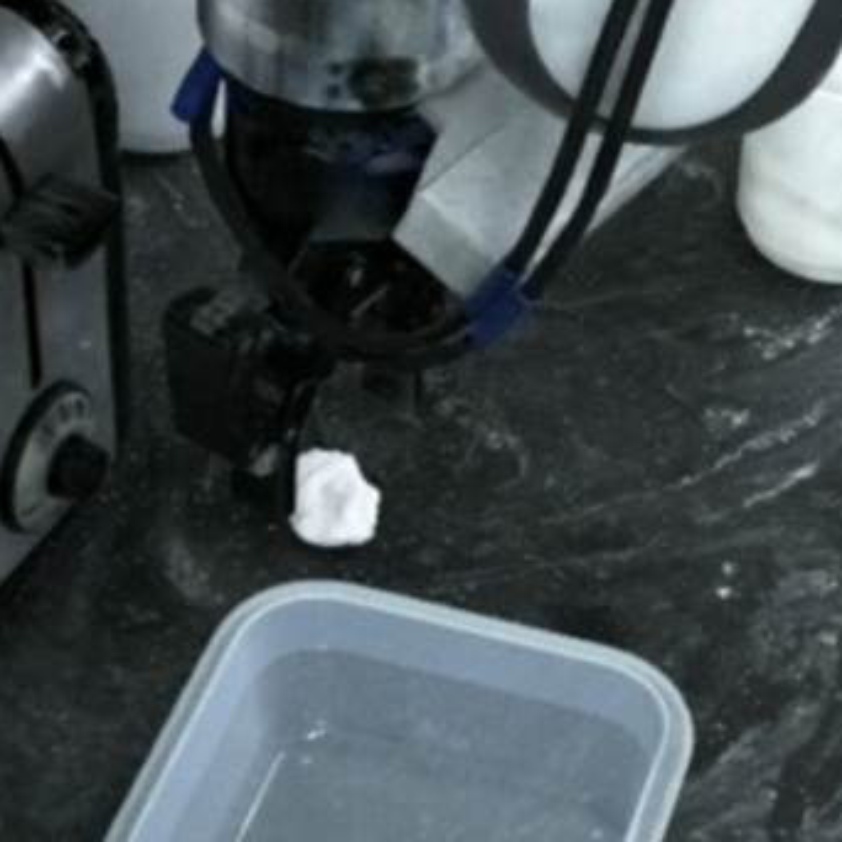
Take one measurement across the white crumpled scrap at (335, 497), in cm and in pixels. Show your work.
Physical size ≈ 3.2 cm
Edge pixels: (328, 546), (342, 455)
Size in the image = √((342 − 328)² + (546 − 455)²) = 92 px
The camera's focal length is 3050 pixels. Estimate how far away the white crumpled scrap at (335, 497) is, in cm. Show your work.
Depth = focal length × physical size ÷ size in the image = 3050 × 3.2 ÷ 92 = 106.1 cm
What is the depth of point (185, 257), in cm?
114.3
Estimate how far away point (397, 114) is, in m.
0.891
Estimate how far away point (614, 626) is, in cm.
102.1
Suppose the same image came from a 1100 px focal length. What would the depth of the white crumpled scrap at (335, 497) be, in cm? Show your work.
Depth = focal length × physical size ÷ size in the image = 1100 × 3.2 ÷ 92 = 38.3 cm
